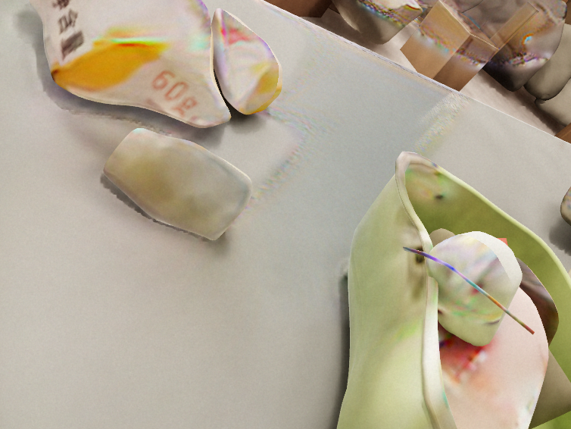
how far is the spot at pixel column 120, row 189 from the snack bag at column 145, row 57 in real life
[1] 11.6 centimeters [2] 36.5 centimeters [3] 24.9 centimeters [4] 17.0 centimeters
1

I'd like the distance from the camera to the snack bag at column 145, row 57.
[1] 38.7 centimeters [2] 20.9 centimeters [3] 71.4 centimeters
1

In this picture, how far from the camera is the spot at pixel column 263, row 67?
[1] 47.6 centimeters [2] 82.5 centimeters
1

Tell me the distance from the viewpoint to the spot at pixel column 120, row 189.
[1] 33.9 centimeters [2] 59.6 centimeters [3] 104.8 centimeters
1

distance the spot at pixel column 176, row 101 and the spot at pixel column 478, row 408
[1] 32.2 centimeters [2] 55.9 centimeters
1

In this picture, how far from the camera is the spot at pixel column 398, row 283?
[1] 59.3 centimeters [2] 33.5 centimeters [3] 104.9 centimeters
2

Compute the depth of the spot at pixel column 176, row 101 in camera coordinates.
[1] 60.5 centimeters [2] 41.0 centimeters
2

How do the spot at pixel column 153, row 4 and the spot at pixel column 516, row 415 compare, which is closer to the camera?
[1] the spot at pixel column 153, row 4 [2] the spot at pixel column 516, row 415
2

